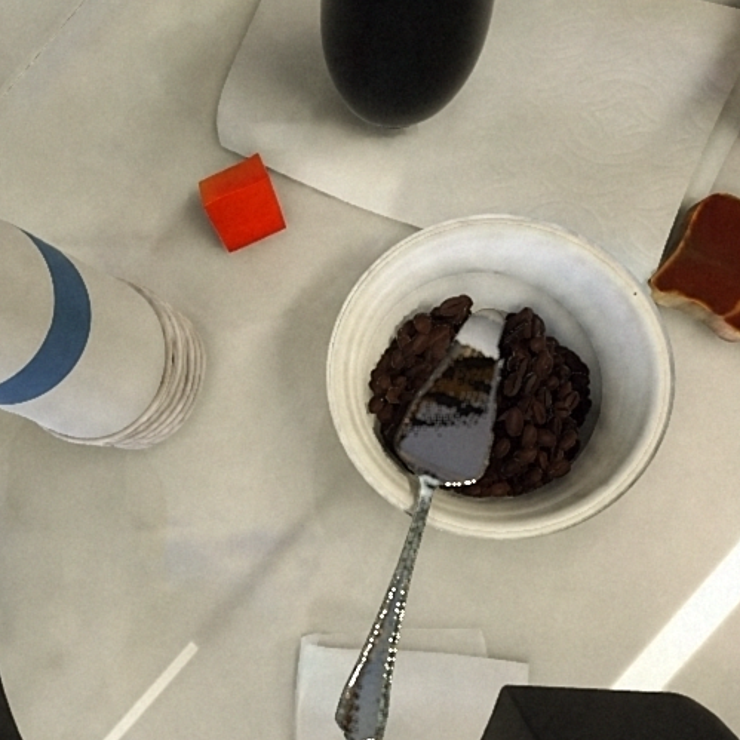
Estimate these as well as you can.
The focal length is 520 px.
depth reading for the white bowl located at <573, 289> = 0.29 m
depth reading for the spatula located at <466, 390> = 0.29 m
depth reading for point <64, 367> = 0.18 m
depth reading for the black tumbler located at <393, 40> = 0.26 m
